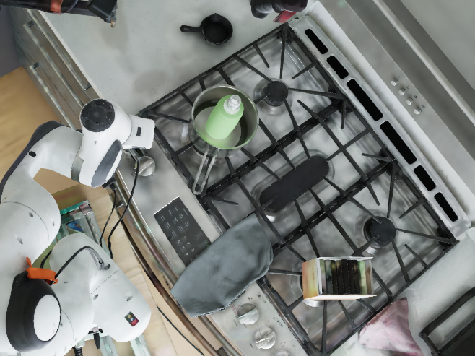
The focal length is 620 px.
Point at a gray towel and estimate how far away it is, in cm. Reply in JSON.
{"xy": [223, 260], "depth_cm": 155.4}
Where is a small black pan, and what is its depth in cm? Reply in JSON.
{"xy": [215, 30], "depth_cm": 177.8}
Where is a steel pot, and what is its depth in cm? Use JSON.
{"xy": [211, 94], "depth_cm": 160.1}
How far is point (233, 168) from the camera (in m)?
1.617
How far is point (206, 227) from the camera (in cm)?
157.3
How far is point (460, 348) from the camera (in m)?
1.612
